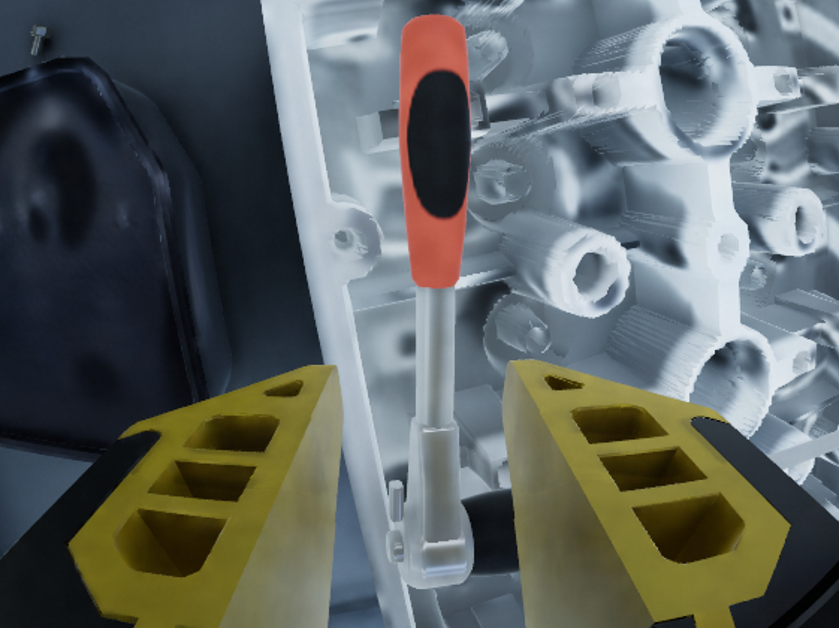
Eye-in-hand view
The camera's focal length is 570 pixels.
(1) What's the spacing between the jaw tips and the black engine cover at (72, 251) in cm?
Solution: 17.1 cm
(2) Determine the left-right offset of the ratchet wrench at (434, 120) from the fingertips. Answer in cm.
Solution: right 0.2 cm
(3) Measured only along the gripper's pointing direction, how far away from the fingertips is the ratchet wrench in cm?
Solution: 3.3 cm
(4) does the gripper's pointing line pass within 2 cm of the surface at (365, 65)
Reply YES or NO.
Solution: NO
